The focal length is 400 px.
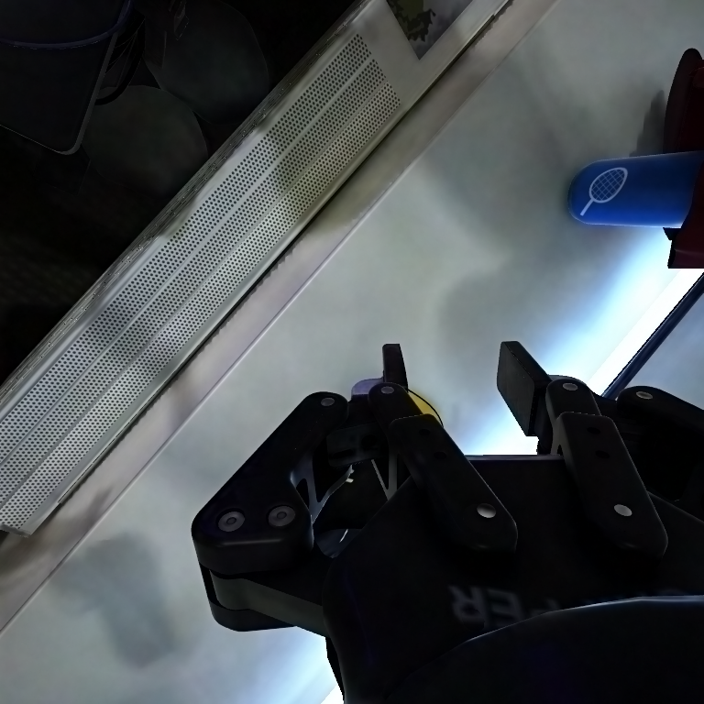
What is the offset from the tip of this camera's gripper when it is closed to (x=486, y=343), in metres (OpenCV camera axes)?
(0.126, -0.016, 0.329)

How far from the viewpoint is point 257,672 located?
51.1 centimetres

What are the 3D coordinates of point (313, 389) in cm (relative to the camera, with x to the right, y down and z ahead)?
(-4.0, 3.8, 41.5)

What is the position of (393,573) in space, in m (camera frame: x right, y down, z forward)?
(0.007, 0.039, 0.070)

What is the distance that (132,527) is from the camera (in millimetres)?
379

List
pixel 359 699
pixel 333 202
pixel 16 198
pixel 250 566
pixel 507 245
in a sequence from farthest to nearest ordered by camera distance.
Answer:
1. pixel 16 198
2. pixel 333 202
3. pixel 507 245
4. pixel 250 566
5. pixel 359 699

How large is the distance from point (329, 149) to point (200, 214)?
181mm

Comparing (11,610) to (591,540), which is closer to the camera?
(591,540)

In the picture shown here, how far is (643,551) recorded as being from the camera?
66 millimetres

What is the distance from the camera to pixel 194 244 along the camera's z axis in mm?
478

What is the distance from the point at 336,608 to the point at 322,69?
0.556 meters

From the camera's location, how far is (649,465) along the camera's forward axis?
0.121 meters

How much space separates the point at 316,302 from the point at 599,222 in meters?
0.344

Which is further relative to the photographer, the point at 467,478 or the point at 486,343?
the point at 486,343

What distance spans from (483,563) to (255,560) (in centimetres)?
4.2

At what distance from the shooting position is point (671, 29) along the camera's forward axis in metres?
0.468

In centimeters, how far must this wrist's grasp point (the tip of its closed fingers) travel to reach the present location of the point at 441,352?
31.0

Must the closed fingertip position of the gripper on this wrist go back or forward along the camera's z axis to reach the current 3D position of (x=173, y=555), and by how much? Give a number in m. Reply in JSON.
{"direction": "forward", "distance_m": 0.237}

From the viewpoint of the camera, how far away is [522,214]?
0.460 metres

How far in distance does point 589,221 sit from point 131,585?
0.632m

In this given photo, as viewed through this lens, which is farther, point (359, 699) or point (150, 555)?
point (150, 555)

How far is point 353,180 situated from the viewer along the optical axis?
1.780 ft

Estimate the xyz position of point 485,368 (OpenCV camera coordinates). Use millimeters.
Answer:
(170, 22, 513)

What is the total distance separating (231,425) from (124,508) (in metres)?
0.119

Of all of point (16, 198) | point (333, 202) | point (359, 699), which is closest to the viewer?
point (359, 699)

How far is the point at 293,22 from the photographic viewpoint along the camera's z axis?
97.7 centimetres

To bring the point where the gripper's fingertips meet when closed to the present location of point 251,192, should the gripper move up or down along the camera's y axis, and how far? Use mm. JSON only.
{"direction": "up", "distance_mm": 198}
